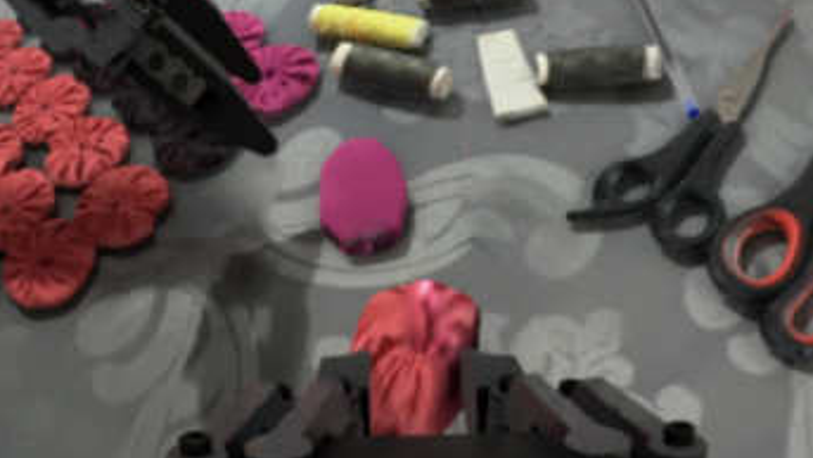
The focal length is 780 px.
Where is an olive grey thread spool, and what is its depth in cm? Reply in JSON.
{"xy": [641, 58], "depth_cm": 35.0}
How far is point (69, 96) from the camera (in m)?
0.41
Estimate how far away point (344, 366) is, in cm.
18.5
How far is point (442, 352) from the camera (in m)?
0.22
